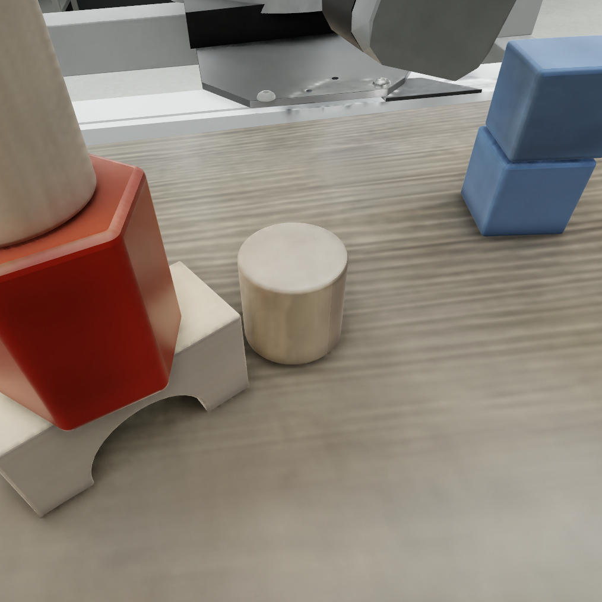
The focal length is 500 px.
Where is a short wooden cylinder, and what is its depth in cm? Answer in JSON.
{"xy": [310, 306], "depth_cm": 12.5}
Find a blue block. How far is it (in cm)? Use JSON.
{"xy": [550, 99], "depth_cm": 14.2}
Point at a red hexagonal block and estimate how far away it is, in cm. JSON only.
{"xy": [45, 302], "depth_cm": 7.7}
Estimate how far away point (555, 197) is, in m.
0.164
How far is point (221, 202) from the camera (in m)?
0.202
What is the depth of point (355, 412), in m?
0.130
